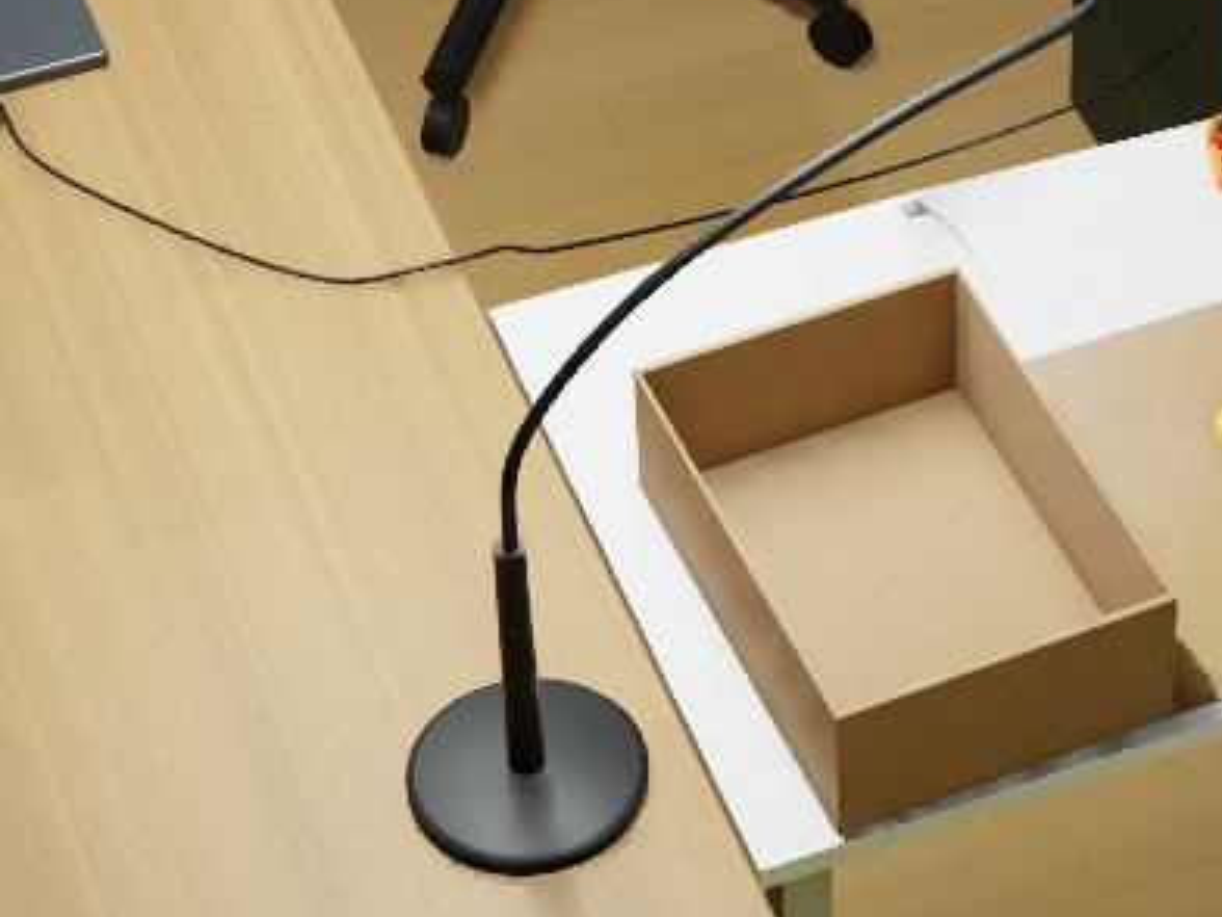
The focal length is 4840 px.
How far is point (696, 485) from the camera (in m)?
2.851
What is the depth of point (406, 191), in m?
3.169
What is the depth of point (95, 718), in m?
2.830
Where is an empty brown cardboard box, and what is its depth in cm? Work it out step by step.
Pixel: (1089, 559)
Opposite edges: (990, 312), (1138, 729)
Size in pixels = √((1138 − 990)² + (729 − 312)²) = 442 px
Physical size ≈ 27.8 cm
Depth = focal length × physical size / size in pixels = 4840 × 27.8 / 442 = 304.4 cm
